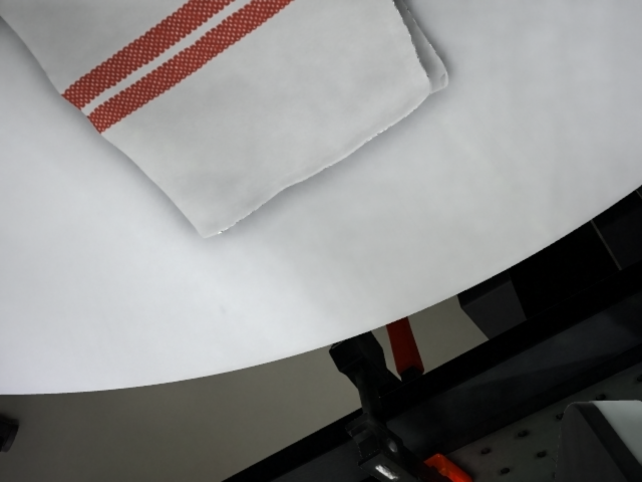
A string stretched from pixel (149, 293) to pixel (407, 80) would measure 17.9 cm.
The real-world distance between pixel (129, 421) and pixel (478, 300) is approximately 81.7 cm.
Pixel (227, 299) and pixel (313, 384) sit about 114.8 cm from each other.
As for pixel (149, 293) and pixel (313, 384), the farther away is pixel (313, 384).
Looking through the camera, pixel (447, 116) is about 33.6 cm away.
